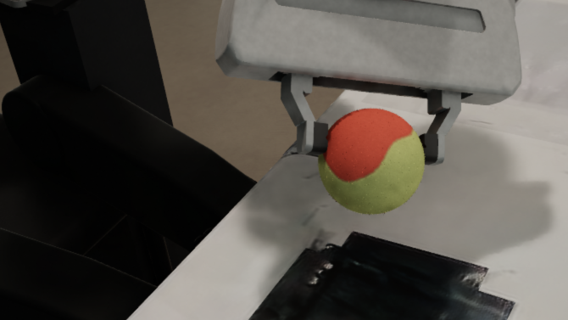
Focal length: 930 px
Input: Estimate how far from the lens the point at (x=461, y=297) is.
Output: 23.3 in
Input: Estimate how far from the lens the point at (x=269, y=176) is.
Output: 28.5 in
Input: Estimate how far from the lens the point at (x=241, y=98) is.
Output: 90.1 in
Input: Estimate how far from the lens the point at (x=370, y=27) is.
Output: 22.8 in
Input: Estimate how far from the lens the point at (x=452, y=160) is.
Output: 28.0 in
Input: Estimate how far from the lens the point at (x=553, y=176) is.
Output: 26.8 in
